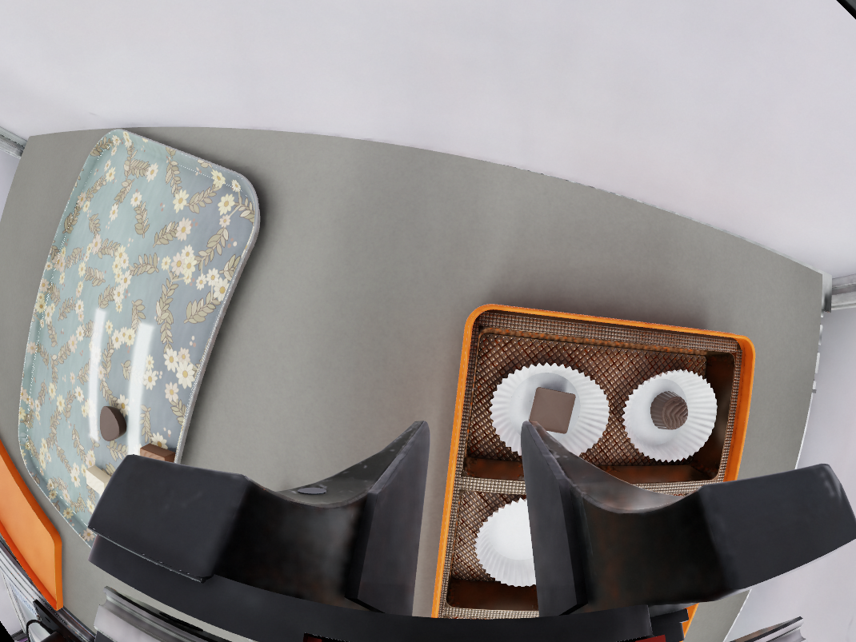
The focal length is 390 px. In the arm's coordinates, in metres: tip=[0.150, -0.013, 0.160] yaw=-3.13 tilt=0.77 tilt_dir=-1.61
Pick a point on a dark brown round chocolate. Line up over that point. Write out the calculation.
Dark brown round chocolate: pixel (665, 407)
Spot straight below the gripper: (470, 390)
Offset right in the image ~ 0.137 m
Offset up in the image ~ -0.020 m
Image right, in the arm's axes = (cos(yaw), sin(yaw)) = (cos(-3.13), sin(-3.13)) = (-1.000, -0.012)
Image up, in the arm's axes = (-sin(yaw), cos(yaw)) = (0.012, -1.000)
Move = offset right * image right + offset up * image up = 0.137 * (-1.000, -0.012) + (-0.020) * (0.012, -1.000) = (-0.137, 0.018) m
New position = tip + move = (0.150, -0.013) + (-0.137, 0.018) = (0.013, 0.005) m
Length of the move = sqrt((-0.137)**2 + 0.018**2) = 0.138 m
Already lined up (within 0.02 m)? 0.138 >= 0.02, so no
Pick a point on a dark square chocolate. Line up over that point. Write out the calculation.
Dark square chocolate: pixel (557, 404)
Spot straight below the gripper: (470, 390)
Offset right in the image ~ 0.057 m
Offset up in the image ~ -0.012 m
Image right, in the arm's axes = (cos(yaw), sin(yaw)) = (cos(-3.13), sin(-3.13)) = (-1.000, -0.012)
Image up, in the arm's axes = (-sin(yaw), cos(yaw)) = (0.012, -1.000)
Move = offset right * image right + offset up * image up = 0.057 * (-1.000, -0.012) + (-0.012) * (0.012, -1.000) = (-0.057, 0.011) m
New position = tip + move = (0.150, -0.013) + (-0.057, 0.011) = (0.093, -0.002) m
Length of the move = sqrt((-0.057)**2 + 0.011**2) = 0.058 m
Already lined up (within 0.02 m)? 0.058 >= 0.02, so no
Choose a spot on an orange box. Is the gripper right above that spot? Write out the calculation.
Orange box: pixel (744, 400)
Spot straight below the gripper: (470, 390)
Offset right in the image ~ 0.192 m
Offset up in the image ~ -0.016 m
Image right, in the arm's axes = (cos(yaw), sin(yaw)) = (cos(-3.13), sin(-3.13)) = (-1.000, -0.012)
Image up, in the arm's axes = (-sin(yaw), cos(yaw)) = (0.012, -1.000)
Move = offset right * image right + offset up * image up = 0.192 * (-1.000, -0.012) + (-0.016) * (0.012, -1.000) = (-0.192, 0.014) m
New position = tip + move = (0.150, -0.013) + (-0.192, 0.014) = (-0.042, 0.001) m
Length of the move = sqrt((-0.192)**2 + 0.014**2) = 0.193 m
Lined up (within 0.02 m)? 0.193 >= 0.02, so no
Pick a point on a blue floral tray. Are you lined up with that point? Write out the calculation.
Blue floral tray: pixel (142, 244)
Spot straight below the gripper: (470, 390)
Offset right in the image ~ -0.303 m
Offset up in the image ~ 0.111 m
Image right, in the arm's axes = (cos(yaw), sin(yaw)) = (cos(-3.13), sin(-3.13)) = (-1.000, -0.012)
Image up, in the arm's axes = (-sin(yaw), cos(yaw)) = (0.012, -1.000)
Move = offset right * image right + offset up * image up = -0.303 * (-1.000, -0.012) + 0.111 * (0.012, -1.000) = (0.304, -0.107) m
New position = tip + move = (0.150, -0.013) + (0.304, -0.107) = (0.454, -0.120) m
Length of the move = sqrt(0.304**2 + (-0.107)**2) = 0.322 m
Lined up (within 0.02 m)? 0.322 >= 0.02, so no
